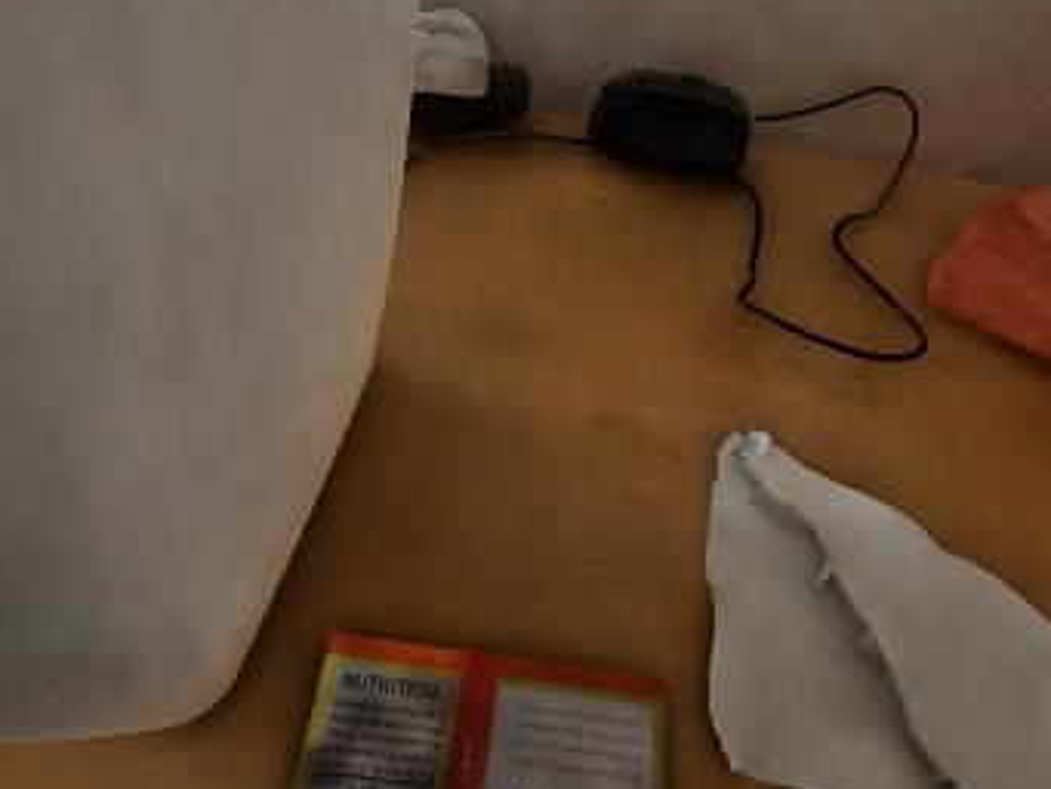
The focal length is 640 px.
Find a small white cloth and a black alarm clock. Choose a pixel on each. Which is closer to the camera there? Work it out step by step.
Small white cloth: pixel (864, 682), depth ≈ 24.9 cm
Black alarm clock: pixel (636, 112), depth ≈ 40.2 cm
Depths: 24.9 < 40.2
Answer: small white cloth
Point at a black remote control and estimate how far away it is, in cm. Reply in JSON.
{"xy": [516, 90], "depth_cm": 41.7}
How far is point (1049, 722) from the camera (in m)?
0.23
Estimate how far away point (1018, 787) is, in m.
0.22
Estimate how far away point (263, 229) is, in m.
0.12
